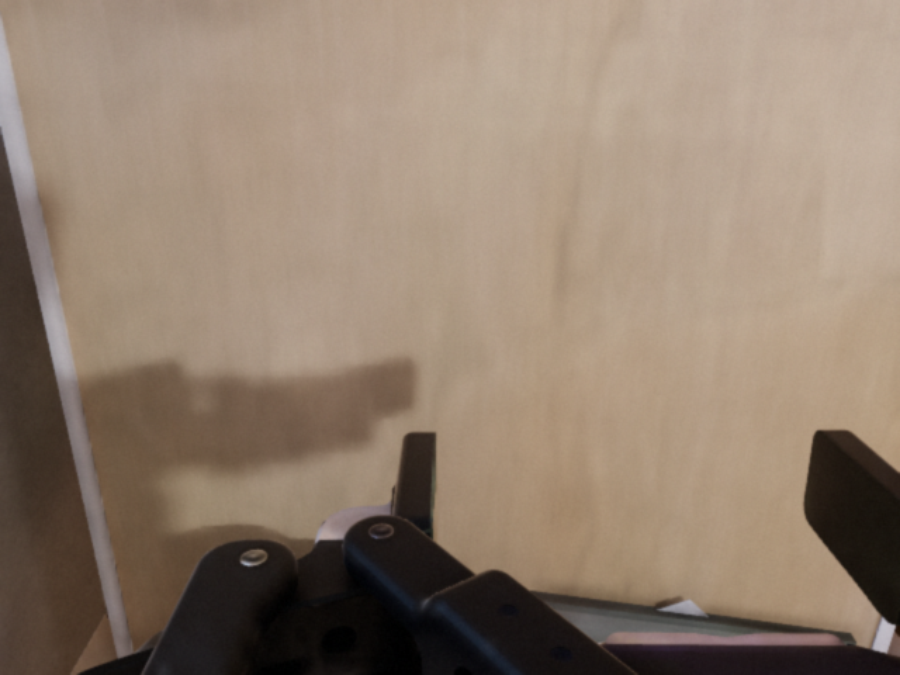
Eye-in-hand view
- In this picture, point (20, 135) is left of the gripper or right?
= left
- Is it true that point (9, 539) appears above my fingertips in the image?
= no
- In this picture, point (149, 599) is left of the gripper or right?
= left
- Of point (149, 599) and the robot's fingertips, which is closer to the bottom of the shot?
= point (149, 599)
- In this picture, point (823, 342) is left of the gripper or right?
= right
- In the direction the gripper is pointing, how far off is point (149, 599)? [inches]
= 4.6
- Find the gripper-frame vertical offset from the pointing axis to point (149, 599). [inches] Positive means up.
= -5.2
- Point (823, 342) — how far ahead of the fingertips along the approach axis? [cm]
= 10.9
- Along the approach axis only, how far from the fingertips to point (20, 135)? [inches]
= 3.8
